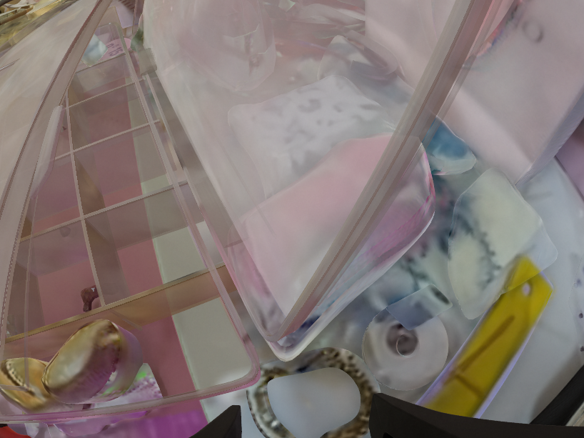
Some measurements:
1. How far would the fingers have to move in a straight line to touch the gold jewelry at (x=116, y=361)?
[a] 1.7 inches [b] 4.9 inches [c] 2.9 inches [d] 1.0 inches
c
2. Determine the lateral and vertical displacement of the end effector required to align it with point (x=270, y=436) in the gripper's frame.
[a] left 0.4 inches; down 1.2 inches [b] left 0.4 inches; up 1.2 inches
a
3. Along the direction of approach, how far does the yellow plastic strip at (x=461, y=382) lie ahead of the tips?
1.1 inches
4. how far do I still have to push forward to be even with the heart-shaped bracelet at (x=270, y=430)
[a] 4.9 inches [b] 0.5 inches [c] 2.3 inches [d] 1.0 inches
d
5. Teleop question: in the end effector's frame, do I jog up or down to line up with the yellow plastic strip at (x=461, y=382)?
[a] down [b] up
a
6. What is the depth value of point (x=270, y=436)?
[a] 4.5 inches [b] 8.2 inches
a
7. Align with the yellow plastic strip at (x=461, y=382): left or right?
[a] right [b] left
a
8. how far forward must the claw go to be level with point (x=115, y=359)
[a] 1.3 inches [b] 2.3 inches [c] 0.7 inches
c
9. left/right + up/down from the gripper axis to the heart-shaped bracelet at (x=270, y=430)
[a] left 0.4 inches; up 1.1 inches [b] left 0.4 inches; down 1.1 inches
b
